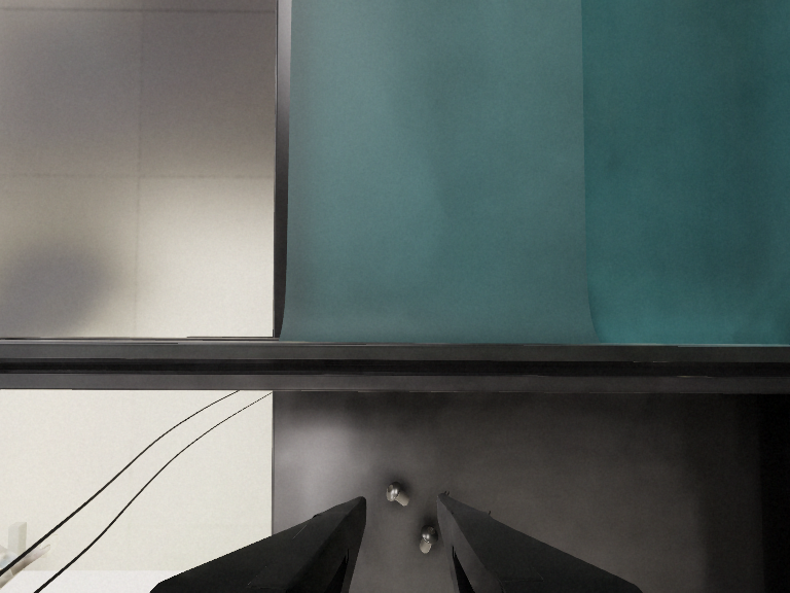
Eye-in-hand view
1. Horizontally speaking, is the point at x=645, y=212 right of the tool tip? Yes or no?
yes
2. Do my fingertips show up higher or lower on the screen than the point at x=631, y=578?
higher
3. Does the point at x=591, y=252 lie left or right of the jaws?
right
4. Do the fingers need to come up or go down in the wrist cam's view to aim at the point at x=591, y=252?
up
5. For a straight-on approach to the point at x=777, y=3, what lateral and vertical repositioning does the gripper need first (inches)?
7.1 inches right; 8.9 inches up
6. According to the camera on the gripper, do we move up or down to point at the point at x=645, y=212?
up
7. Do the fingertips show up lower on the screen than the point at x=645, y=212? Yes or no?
yes
